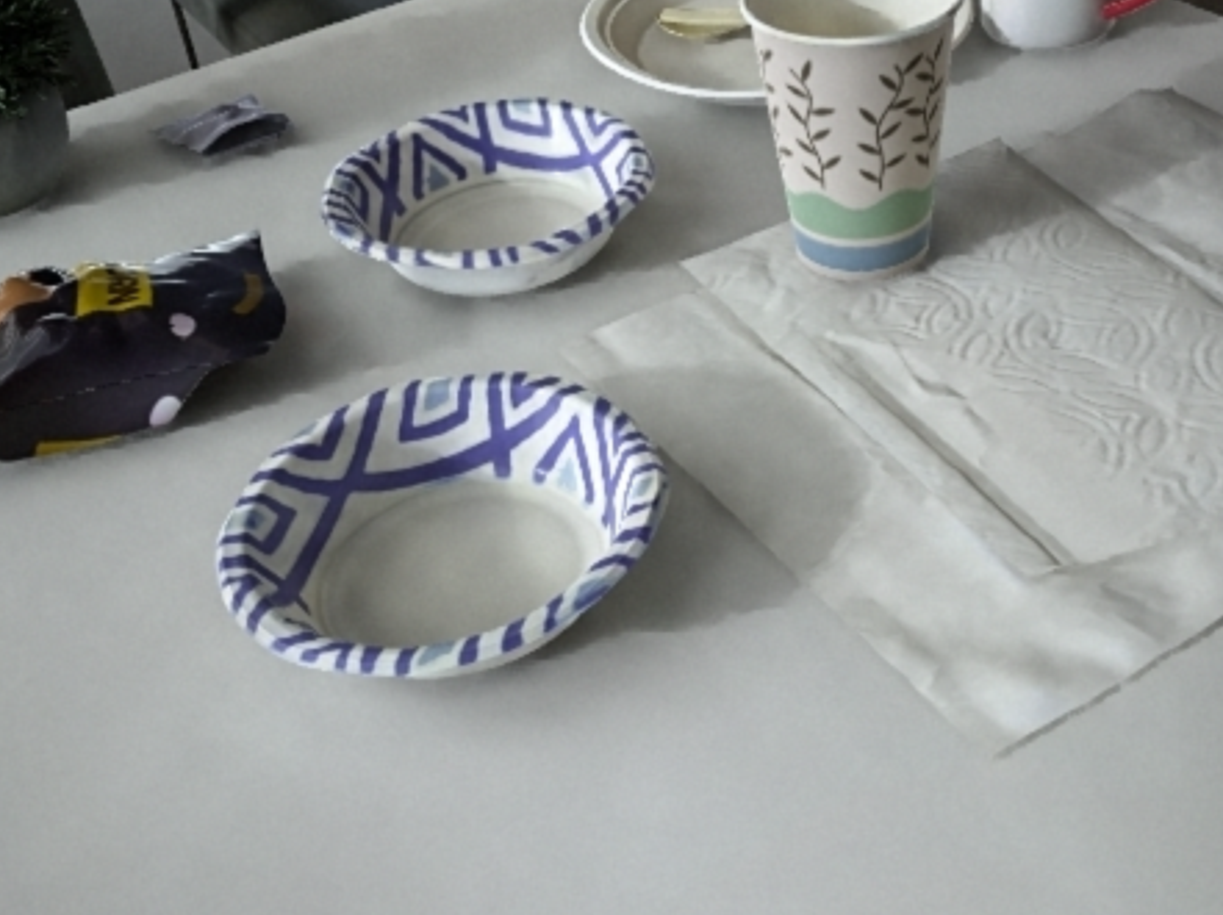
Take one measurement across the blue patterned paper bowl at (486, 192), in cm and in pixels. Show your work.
Real span ≈ 14.5 cm
Opposite edges: (324, 222), (653, 174)
Span in the image = √((653 - 324)² + (222 - 174)²) = 332 px
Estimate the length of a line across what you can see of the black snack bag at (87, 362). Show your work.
Real span ≈ 7.1 cm
Opposite edges: (69, 269), (103, 440)
Span in the image = √((103 - 69)² + (440 - 269)²) = 174 px
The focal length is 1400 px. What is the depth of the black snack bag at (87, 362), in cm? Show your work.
Depth = focal length × real span / span in the image = 1400 × 7.1 / 174 = 57.1 cm
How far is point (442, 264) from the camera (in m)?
0.584
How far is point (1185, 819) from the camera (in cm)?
40.0
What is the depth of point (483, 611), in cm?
48.1
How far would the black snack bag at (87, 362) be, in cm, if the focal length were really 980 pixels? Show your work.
Depth = focal length × real span / span in the image = 980 × 7.1 / 174 = 40.0 cm
